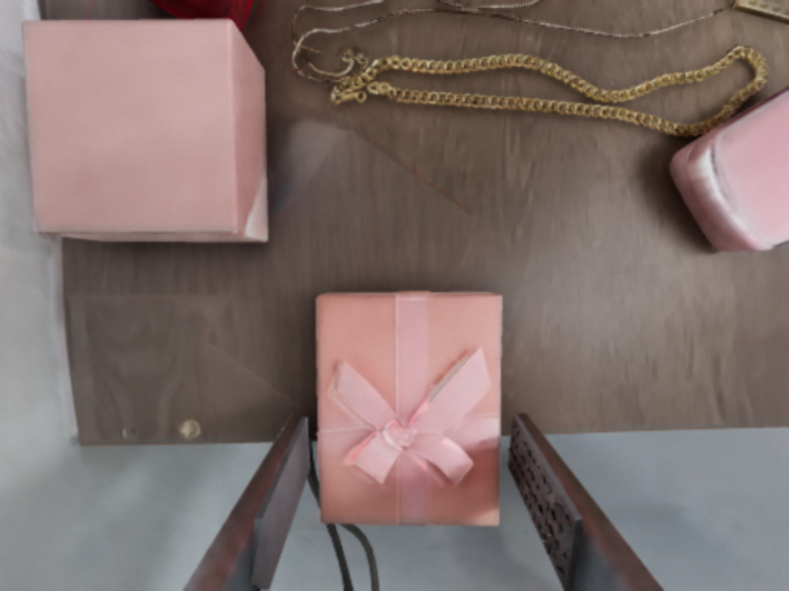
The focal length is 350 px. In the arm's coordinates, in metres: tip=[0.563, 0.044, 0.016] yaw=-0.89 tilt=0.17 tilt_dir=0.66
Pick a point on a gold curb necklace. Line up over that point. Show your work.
Gold curb necklace: pixel (680, 79)
Spot straight below the gripper: (408, 430)
Gap right in the image ≈ 0.117 m
Gap up in the image ≈ 0.152 m
Image right, in the arm's axes = (cos(yaw), sin(yaw)) = (cos(-0.89), sin(-0.89)) = (0.629, -0.777)
Image up, in the arm's axes = (-sin(yaw), cos(yaw)) = (0.777, 0.629)
Move = gap right · image right + gap up · image up = 0.117 · (0.629, -0.777) + 0.152 · (0.777, 0.629) = (0.192, 0.005) m
New position = tip + move = (0.563, 0.044) + (0.192, 0.005) = (0.755, 0.049) m
Length of the move = √(0.192² + 0.005²) = 0.192 m
Lined up already (within 0.02 m)? 0.192 ≥ 0.02, so no
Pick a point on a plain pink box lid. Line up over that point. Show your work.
Plain pink box lid: pixel (151, 96)
Spot straight below the gripper: (408, 430)
Gap right in the image ≈ -0.091 m
Gap up in the image ≈ 0.131 m
Image right, in the arm's axes = (cos(yaw), sin(yaw)) = (cos(-0.89), sin(-0.89)) = (0.629, -0.777)
Image up, in the arm's axes = (-sin(yaw), cos(yaw)) = (0.777, 0.629)
Move = gap right · image right + gap up · image up = -0.091 · (0.629, -0.777) + 0.131 · (0.777, 0.629) = (0.045, 0.153) m
New position = tip + move = (0.563, 0.044) + (0.045, 0.153) = (0.608, 0.197) m
Length of the move = √(0.045² + 0.153²) = 0.159 m
Lined up already (within 0.02 m)? 0.159 ≥ 0.02, so no
